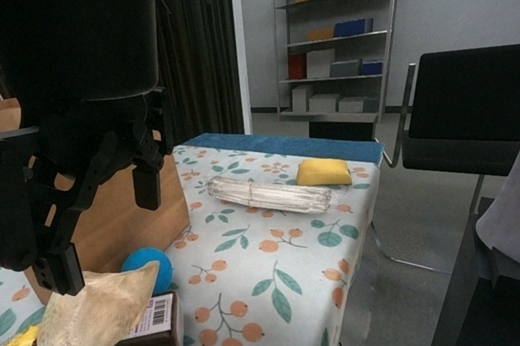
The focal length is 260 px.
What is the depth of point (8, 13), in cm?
10.1
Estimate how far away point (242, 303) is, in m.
0.31
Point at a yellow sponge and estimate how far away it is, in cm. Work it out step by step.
Location: (339, 170)
Endpoints: (297, 172), (349, 171)
Apparent size = √((349 − 297)² + (172 − 171)²) = 52 px
Real size ≈ 10.7 cm
Depth = focal length × real size ÷ apparent size = 260 × 10.7 ÷ 52 = 53.5 cm
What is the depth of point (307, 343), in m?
0.26
